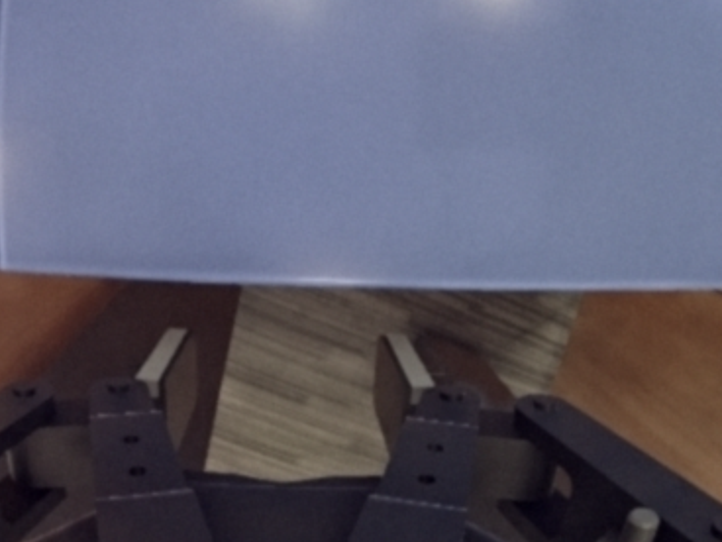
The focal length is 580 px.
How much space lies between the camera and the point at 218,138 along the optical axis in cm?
11.3

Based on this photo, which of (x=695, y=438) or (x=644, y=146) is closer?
(x=644, y=146)

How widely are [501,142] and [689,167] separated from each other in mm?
54

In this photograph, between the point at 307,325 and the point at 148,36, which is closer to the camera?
the point at 148,36

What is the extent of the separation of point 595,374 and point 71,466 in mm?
1043

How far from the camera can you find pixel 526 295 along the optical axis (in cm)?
114.5

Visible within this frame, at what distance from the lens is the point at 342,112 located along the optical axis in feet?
0.378

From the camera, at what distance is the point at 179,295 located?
2.308 feet

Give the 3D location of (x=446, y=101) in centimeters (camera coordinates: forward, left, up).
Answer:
(11.8, -1.9, 3.5)

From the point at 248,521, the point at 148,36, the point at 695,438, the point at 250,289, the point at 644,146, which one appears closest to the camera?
the point at 248,521

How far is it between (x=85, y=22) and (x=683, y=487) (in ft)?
0.459

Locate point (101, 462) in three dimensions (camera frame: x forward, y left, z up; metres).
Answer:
(0.071, 0.035, -0.027)

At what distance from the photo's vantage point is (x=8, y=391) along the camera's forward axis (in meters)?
0.096

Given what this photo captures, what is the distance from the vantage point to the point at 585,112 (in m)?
0.123

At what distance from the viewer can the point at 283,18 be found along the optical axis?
109 millimetres

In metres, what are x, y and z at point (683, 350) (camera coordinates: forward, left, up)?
(0.789, -0.493, -0.127)

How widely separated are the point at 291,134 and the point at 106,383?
62mm

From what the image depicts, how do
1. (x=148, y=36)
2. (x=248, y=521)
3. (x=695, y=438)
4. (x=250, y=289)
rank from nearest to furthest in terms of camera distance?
(x=248, y=521) → (x=148, y=36) → (x=695, y=438) → (x=250, y=289)

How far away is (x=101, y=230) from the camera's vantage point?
0.113m

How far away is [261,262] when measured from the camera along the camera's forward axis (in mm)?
120

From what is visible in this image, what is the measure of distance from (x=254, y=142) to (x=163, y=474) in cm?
6.9

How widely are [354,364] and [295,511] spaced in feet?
3.475

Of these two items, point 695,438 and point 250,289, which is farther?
point 250,289
